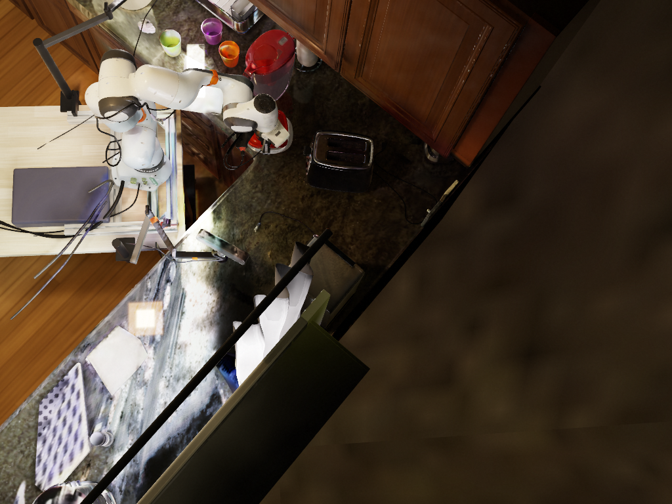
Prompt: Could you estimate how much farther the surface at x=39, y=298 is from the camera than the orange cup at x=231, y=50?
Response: approx. 0.63m

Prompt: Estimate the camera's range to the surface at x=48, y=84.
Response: approx. 3.80m

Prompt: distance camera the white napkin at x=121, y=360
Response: approx. 2.57m

